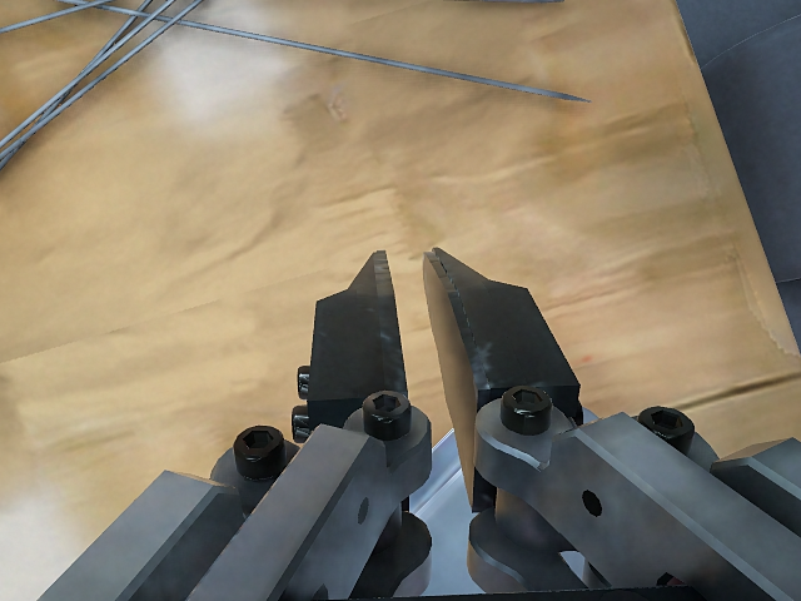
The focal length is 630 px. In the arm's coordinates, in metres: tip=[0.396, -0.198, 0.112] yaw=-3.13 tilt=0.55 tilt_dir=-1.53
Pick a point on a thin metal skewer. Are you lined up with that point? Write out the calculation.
Thin metal skewer: pixel (135, 29)
Spot straight below the gripper: (388, 304)
Error right in the picture ≈ -0.108 m
Error up in the picture ≈ 0.130 m
Picture right, in the arm's axes = (cos(yaw), sin(yaw)) = (cos(-3.13), sin(-3.13)) = (-1.000, -0.012)
Picture up, in the arm's axes = (-sin(yaw), cos(yaw)) = (0.012, -1.000)
Move = error right * picture right + error up * picture up = -0.108 * (-1.000, -0.012) + 0.130 * (0.012, -1.000) = (0.110, -0.129) m
Goal = tip + move = (0.396, -0.198) + (0.110, -0.129) = (0.506, -0.327) m
Distance to move = sqrt(0.110^2 + (-0.129)^2) = 0.170 m
Lined up (within 0.02 m)? 0.170 >= 0.02, so no
